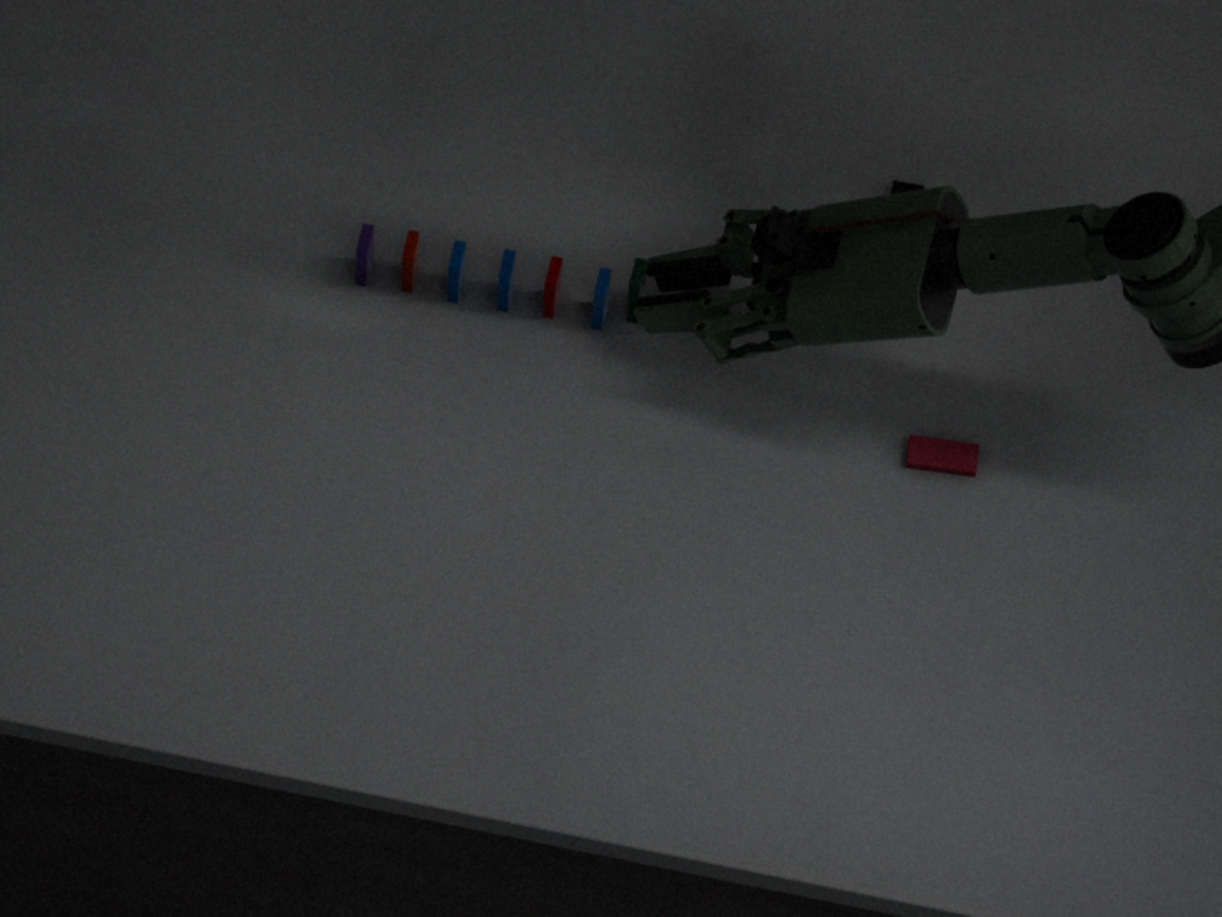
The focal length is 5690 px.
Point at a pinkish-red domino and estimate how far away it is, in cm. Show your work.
Pixel: (943, 450)
Opposite edges: (906, 451), (978, 460)
Size in pixels = √((978 - 906)² + (460 - 451)²) = 73 px
Actual size ≈ 4.5 cm
Depth = focal length · actual size / size in pixels = 5690 · 4.5 / 73 = 350.8 cm
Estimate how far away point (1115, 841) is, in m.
3.437
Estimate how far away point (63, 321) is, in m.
3.582
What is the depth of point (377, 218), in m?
3.624
